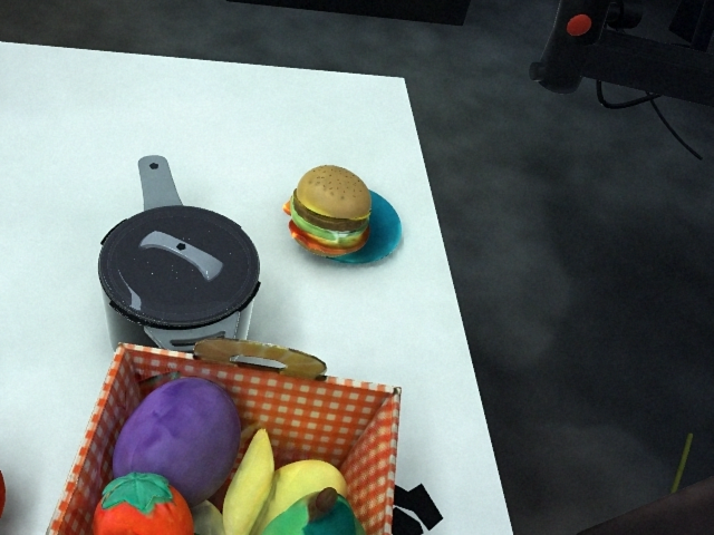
The toy burger at (331, 213) is at a depth of 66.2 cm.
The purple toy fruit is at a depth of 46.2 cm.
The dark saucepan lid is at a depth of 55.0 cm.
